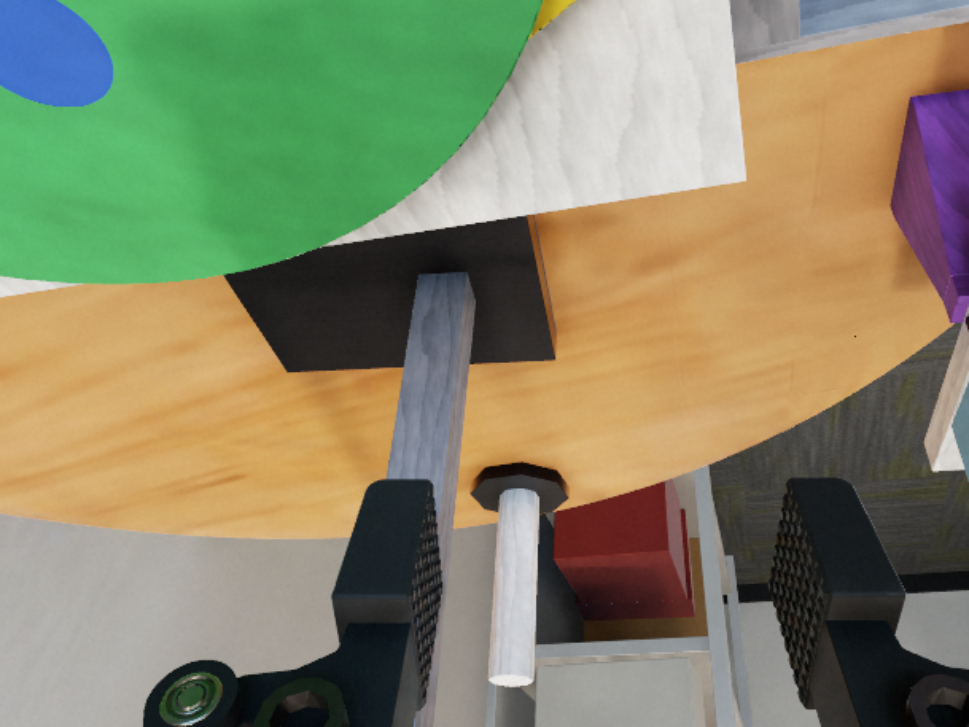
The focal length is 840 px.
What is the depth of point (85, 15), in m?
0.076
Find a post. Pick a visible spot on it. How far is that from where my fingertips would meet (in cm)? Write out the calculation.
Where the fingertips would meet: pixel (608, 558), depth ≈ 9.8 cm
Post: pixel (511, 667), depth ≈ 31.1 cm
Forward = object depth − fingertip depth = 31.1 − 9.8 = 21.3 cm
Right of the fingertips ≈ -2.3 cm
Down from the fingertips ≈ 11.3 cm
Straight-line distance = √(forward² + right² + down²) = √(21.3² + (-2.3)² + 11.3²) = 24.2 cm
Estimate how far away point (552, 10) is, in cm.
8.2
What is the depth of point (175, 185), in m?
0.093
